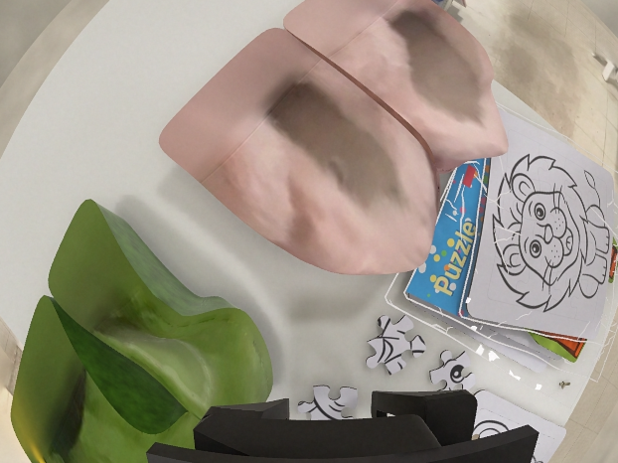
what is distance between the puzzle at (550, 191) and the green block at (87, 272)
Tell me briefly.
11.2 inches
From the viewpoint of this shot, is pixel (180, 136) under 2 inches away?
no
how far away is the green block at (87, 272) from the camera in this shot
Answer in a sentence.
It's roughly 5.3 inches from the lens.
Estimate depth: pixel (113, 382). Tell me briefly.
About 5.1 inches from the camera.
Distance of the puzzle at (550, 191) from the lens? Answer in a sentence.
Its depth is about 6.4 inches.
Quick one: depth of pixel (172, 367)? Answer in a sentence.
The depth is 5.7 inches.
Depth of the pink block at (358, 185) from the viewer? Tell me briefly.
Estimated at 5.8 inches.
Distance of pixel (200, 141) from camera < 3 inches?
no
